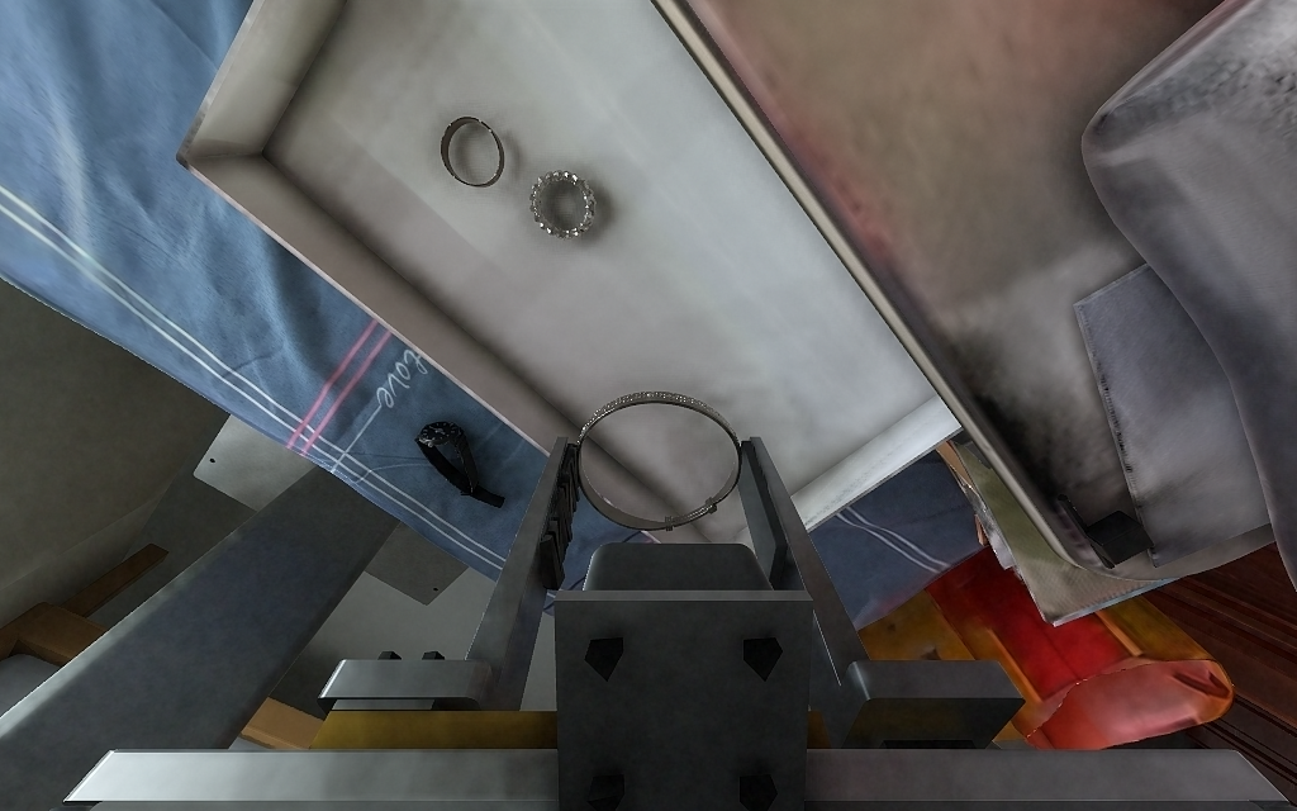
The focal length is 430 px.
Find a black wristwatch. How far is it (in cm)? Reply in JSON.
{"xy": [438, 461], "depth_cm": 42.3}
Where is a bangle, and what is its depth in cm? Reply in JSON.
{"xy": [727, 489], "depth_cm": 15.7}
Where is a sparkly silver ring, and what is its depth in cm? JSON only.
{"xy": [542, 184], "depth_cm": 14.3}
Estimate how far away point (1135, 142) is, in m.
0.09
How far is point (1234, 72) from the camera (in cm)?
8.3
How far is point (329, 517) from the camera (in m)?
0.60
